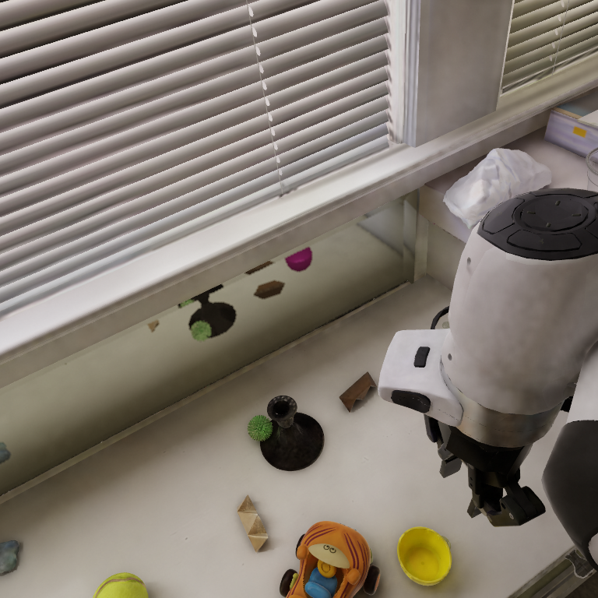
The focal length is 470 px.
Q1. Before the grasp: does the yellow cup at (418, 563) fit within a 10 cm grip aperture?
A1. yes

Q2. Not the pixel distance, the real one: how far is the dark candlestick holder at (293, 448) from the brown angular block at (350, 399)? [centimetres]
A2. about 11.3 cm

Q3. Which object lies further away from the lens, the orange toy car at (331, 575) or the brown angular block at (350, 399)?
A3. the brown angular block

Q4. Length of the straight line joining the yellow cup at (418, 563) and the orange toy car at (331, 575)? [centimetres]
A4. about 11.2 cm

